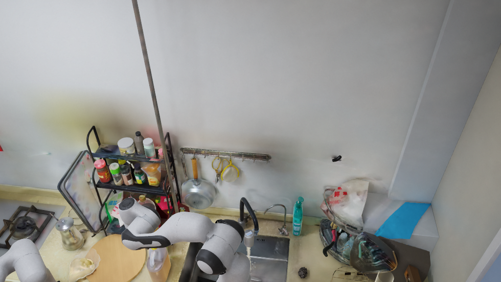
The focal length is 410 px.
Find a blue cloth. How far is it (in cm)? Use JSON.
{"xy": [404, 224], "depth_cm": 197.8}
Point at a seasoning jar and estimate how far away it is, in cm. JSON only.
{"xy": [128, 176], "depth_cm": 210.8}
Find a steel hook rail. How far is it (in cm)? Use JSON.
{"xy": [206, 152], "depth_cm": 211.7}
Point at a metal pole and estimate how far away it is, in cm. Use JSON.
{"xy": [157, 118], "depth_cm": 181.1}
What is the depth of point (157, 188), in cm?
212.1
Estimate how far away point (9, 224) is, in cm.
237.9
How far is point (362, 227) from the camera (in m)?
1.985
